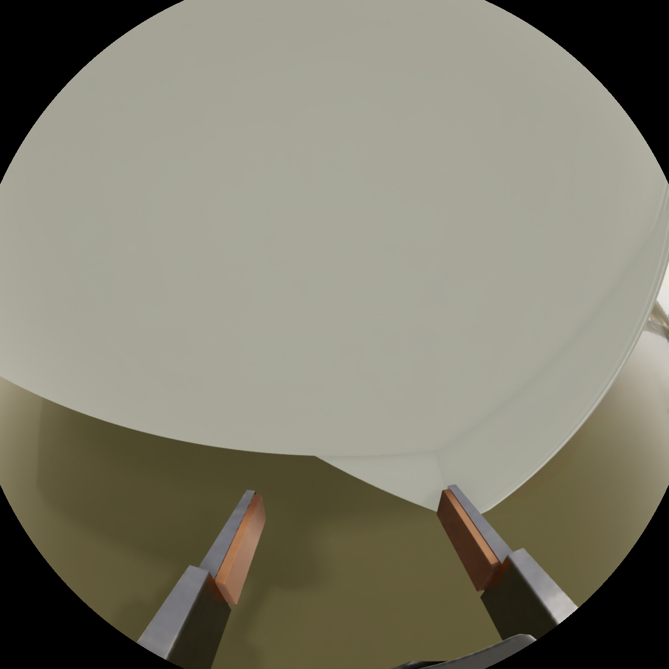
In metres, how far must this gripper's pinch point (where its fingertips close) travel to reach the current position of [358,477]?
0.016

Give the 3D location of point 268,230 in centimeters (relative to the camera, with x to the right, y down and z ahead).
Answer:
(-1.4, -2.3, 5.1)

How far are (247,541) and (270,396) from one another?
53 mm

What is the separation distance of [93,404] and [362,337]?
0.131 meters

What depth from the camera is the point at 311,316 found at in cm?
6.3

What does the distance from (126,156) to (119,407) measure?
9.9 cm

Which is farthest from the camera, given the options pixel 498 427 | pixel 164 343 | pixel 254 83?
pixel 498 427

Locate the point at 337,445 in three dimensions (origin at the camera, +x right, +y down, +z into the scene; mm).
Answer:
(1, 44, 94)

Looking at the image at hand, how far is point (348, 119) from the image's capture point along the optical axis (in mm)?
38

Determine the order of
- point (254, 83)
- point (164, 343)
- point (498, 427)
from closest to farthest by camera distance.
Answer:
point (254, 83), point (164, 343), point (498, 427)

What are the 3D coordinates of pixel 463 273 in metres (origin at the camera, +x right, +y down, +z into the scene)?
(0.033, -0.016, 0.058)

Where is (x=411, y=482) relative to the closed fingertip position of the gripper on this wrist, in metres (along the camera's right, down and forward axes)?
(0.026, -0.007, 0.009)

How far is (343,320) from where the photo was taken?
0.210 ft

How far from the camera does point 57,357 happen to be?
0.212 ft

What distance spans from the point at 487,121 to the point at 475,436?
0.371 ft

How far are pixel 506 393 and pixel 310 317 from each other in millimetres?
85

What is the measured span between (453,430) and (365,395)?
0.161 feet

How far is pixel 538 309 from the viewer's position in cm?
6.5

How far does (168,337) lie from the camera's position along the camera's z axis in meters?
0.064

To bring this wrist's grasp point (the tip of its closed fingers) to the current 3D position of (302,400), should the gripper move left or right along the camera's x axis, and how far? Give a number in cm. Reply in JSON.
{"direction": "left", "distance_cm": 1.8}

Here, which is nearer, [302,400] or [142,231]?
[142,231]

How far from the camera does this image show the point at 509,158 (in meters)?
0.041

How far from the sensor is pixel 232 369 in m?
0.071

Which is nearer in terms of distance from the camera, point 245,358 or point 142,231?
point 142,231

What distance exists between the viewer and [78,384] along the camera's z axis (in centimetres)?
7.3
